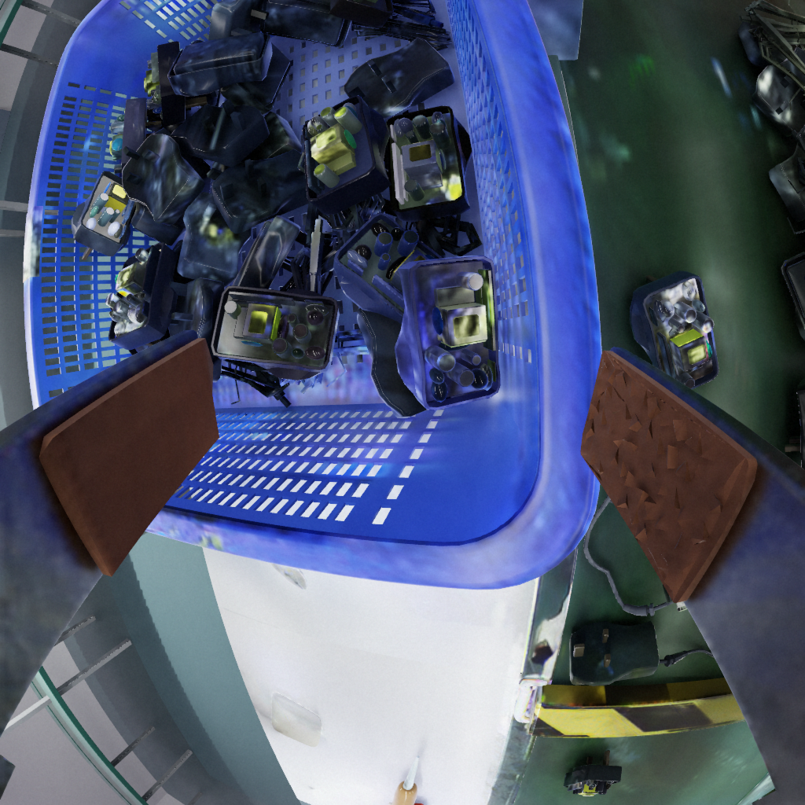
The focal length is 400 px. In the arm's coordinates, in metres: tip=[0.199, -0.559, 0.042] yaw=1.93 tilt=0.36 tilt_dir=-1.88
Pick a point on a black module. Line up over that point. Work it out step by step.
Black module: at (685, 341)
Spot straight below the gripper: (471, 360)
Error right in the picture ≈ 0.125 m
Error up in the picture ≈ 0.020 m
Picture right, in the arm's axes = (cos(yaw), sin(yaw)) = (cos(1.93), sin(1.93)) = (-0.352, 0.936)
Picture up, in the arm's axes = (-sin(yaw), cos(yaw)) = (-0.936, -0.352)
Move = error right × picture right + error up × picture up = 0.125 × (-0.352, 0.936) + 0.020 × (-0.936, -0.352) = (-0.063, 0.110) m
Target = tip + move = (0.199, -0.559) + (-0.063, 0.110) = (0.136, -0.449) m
Length of the move = √((-0.063)² + 0.110²) = 0.127 m
Lined up before the move (within 0.02 m)? 0.127 ≥ 0.02, so no
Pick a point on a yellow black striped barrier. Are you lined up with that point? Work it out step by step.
Yellow black striped barrier: at (694, 711)
Spot straight below the gripper: (471, 360)
Error right in the picture ≈ 0.248 m
Error up in the picture ≈ -0.302 m
Picture right, in the arm's axes = (cos(yaw), sin(yaw)) = (cos(1.93), sin(1.93)) = (-0.352, 0.936)
Picture up, in the arm's axes = (-sin(yaw), cos(yaw)) = (-0.936, -0.352)
Move = error right × picture right + error up × picture up = 0.248 × (-0.352, 0.936) + (-0.302) × (-0.936, -0.352) = (0.195, 0.338) m
Target = tip + move = (0.199, -0.559) + (0.195, 0.338) = (0.394, -0.221) m
Length of the move = √(0.195² + 0.338²) = 0.390 m
Lined up (within 0.02 m)? 0.390 ≥ 0.02, so no
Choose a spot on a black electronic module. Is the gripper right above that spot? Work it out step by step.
Black electronic module: at (611, 651)
Spot straight below the gripper: (471, 360)
Error right in the picture ≈ 0.130 m
Error up in the picture ≈ -0.218 m
Picture right, in the arm's axes = (cos(yaw), sin(yaw)) = (cos(1.93), sin(1.93)) = (-0.352, 0.936)
Picture up, in the arm's axes = (-sin(yaw), cos(yaw)) = (-0.936, -0.352)
Move = error right × picture right + error up × picture up = 0.130 × (-0.352, 0.936) + (-0.218) × (-0.936, -0.352) = (0.158, 0.198) m
Target = tip + move = (0.199, -0.559) + (0.158, 0.198) = (0.357, -0.361) m
Length of the move = √(0.158² + 0.198²) = 0.253 m
Lined up (within 0.02 m)? 0.253 ≥ 0.02, so no
